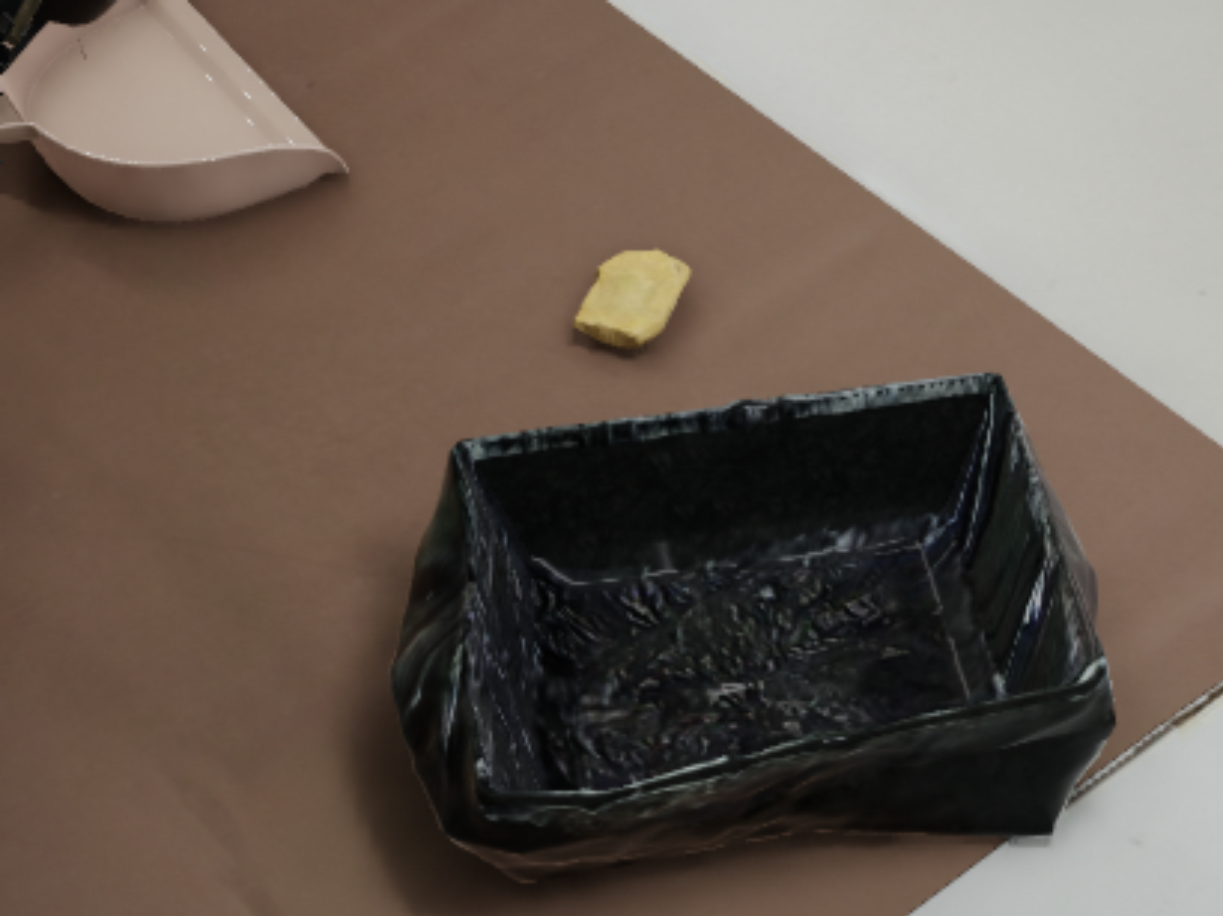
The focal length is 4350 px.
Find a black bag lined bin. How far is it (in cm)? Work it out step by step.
Pixel: (708, 583)
Edges: (387, 676), (1097, 595)
Apparent span = √((1097 − 387)² + (676 − 595)²) = 715 px
Physical span ≈ 38.1 cm
Depth = focal length × physical span / apparent span = 4350 × 38.1 / 715 = 231.8 cm
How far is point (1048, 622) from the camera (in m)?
2.340
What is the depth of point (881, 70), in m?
2.766
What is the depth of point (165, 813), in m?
2.364
